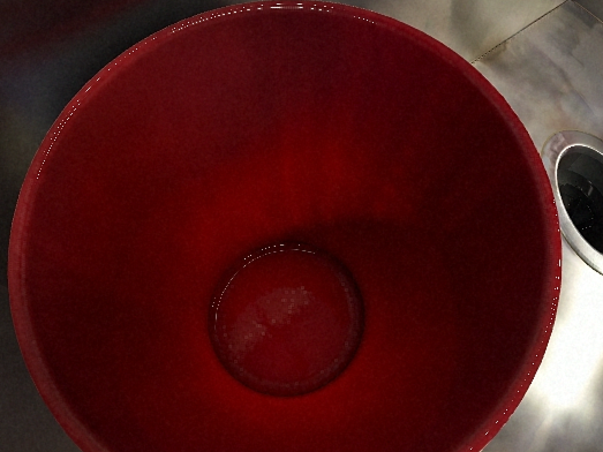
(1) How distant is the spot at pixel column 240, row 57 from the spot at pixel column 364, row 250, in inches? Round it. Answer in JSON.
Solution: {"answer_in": 3}
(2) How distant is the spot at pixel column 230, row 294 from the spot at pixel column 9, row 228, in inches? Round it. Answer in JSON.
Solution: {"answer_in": 4}
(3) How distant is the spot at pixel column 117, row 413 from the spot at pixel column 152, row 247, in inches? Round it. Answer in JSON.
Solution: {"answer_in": 2}
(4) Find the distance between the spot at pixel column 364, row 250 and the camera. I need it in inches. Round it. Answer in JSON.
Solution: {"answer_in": 5}
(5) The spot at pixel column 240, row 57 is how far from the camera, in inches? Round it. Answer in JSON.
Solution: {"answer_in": 3}
